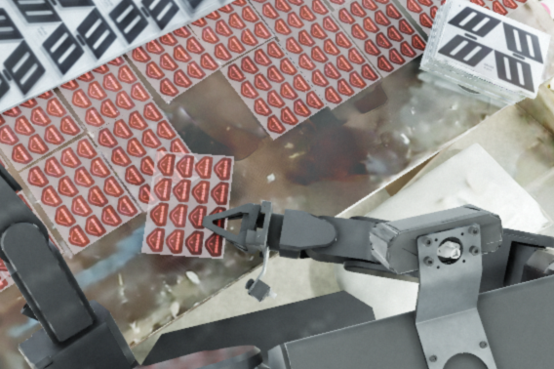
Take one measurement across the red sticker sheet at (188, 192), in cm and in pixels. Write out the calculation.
Real size ≈ 16.2 cm
Edge pixels: (182, 255), (193, 153)
Apparent size = sqrt((193 - 182)^2 + (255 - 153)^2) = 103 px
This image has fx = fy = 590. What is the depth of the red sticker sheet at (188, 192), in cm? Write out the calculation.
Distance from the camera = focal length * real size / apparent size = 590 * 16.2 / 103 = 92.8 cm
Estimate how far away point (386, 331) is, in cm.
44.8
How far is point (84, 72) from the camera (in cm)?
100.7
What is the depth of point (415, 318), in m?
0.449
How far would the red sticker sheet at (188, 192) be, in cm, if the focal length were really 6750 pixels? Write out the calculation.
Distance from the camera = focal length * real size / apparent size = 6750 * 16.2 / 103 = 1061.7 cm
